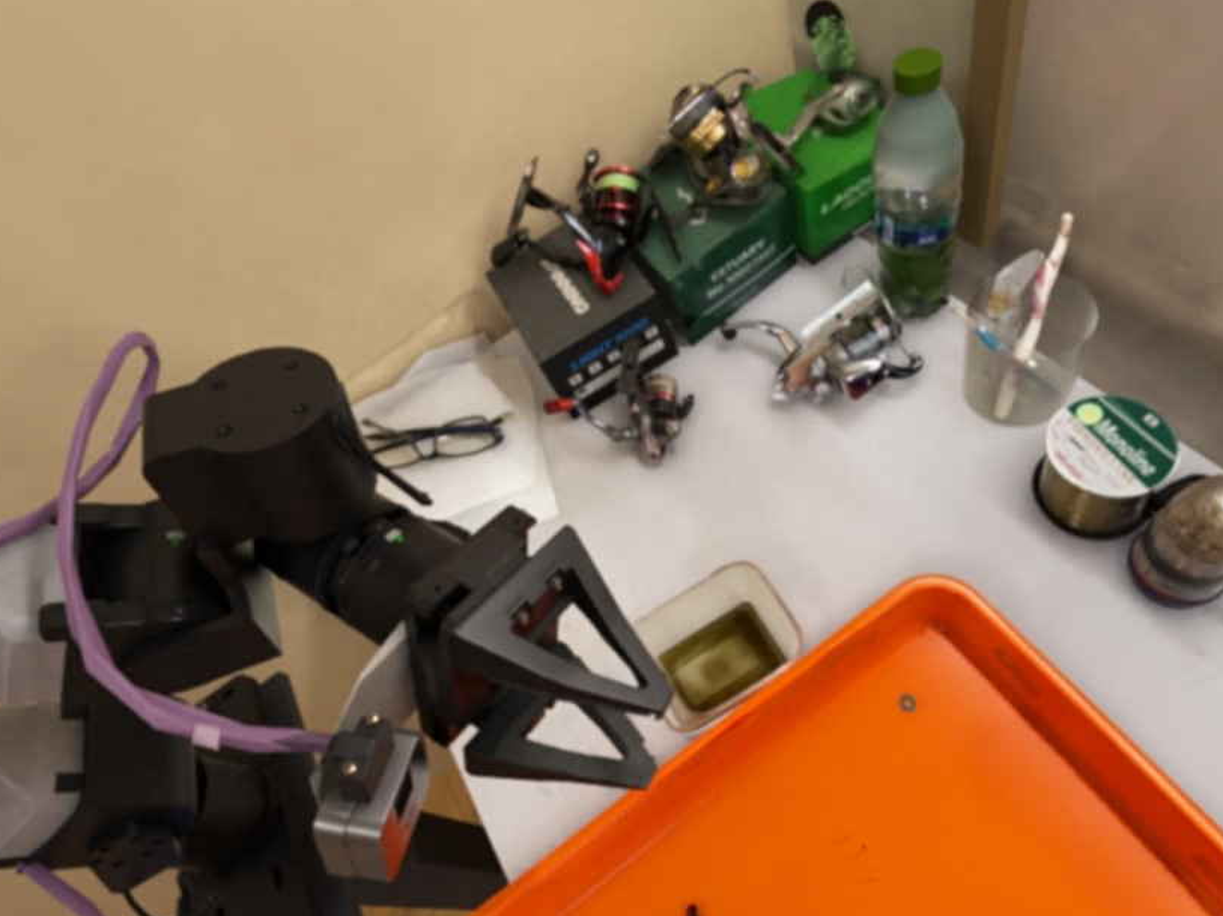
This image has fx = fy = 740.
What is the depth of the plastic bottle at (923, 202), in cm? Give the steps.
Physical span: about 6.0 cm
Edge pixels: (875, 202), (959, 202)
Apparent span = 959 - 875 = 84 px
Depth = focal length * physical span / apparent span = 740 * 6.0 / 84 = 52.9 cm
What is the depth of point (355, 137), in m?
0.571
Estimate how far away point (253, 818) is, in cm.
47.5
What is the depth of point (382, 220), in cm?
62.4
